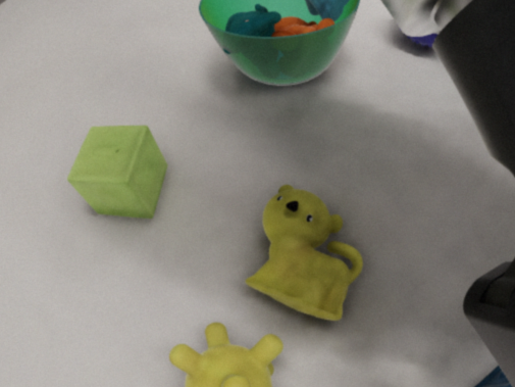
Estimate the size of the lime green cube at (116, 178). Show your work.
Physical size ≈ 7.5 cm
Opposite edges: (113, 215), (121, 125)
Apparent size = √((121 - 113)² + (215 - 125)²) = 90 px
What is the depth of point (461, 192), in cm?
24.1
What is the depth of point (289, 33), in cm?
31.1
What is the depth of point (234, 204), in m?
0.277
